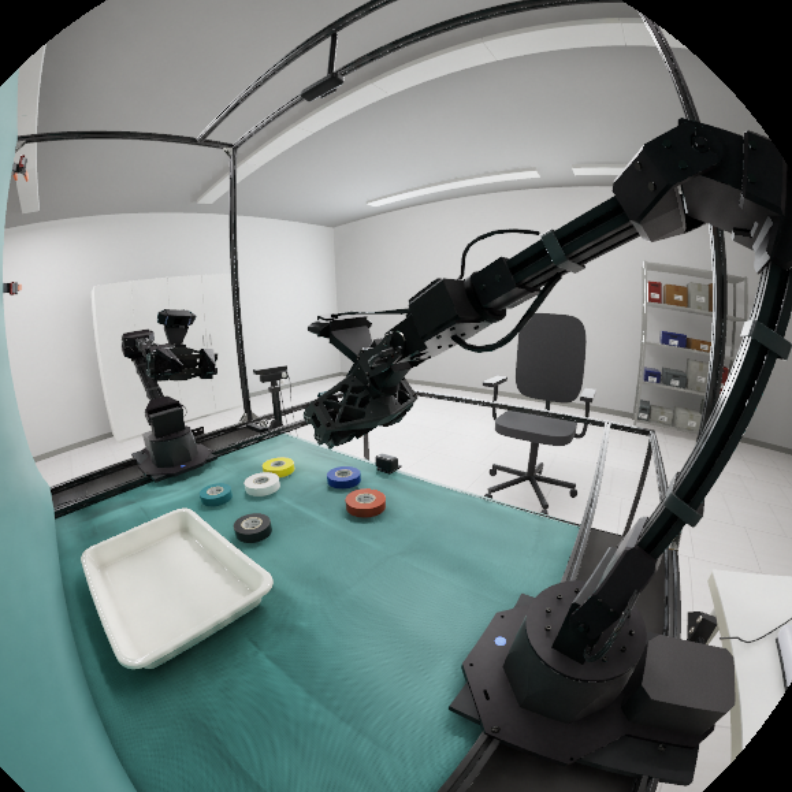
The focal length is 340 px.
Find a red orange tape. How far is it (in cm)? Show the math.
Location: (371, 495)
Opposite edges: (346, 502), (385, 502)
Apparent size = 385 − 346 = 39 px
True size ≈ 7.1 cm
Distance = focal length × true size ÷ apparent size = 340 × 7.1 ÷ 39 = 61.9 cm
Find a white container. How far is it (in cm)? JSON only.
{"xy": [186, 565], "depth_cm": 46.3}
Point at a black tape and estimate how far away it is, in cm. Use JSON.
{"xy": [248, 535], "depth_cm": 52.5}
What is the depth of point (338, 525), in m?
0.581
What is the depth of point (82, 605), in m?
0.345
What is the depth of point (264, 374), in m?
1.024
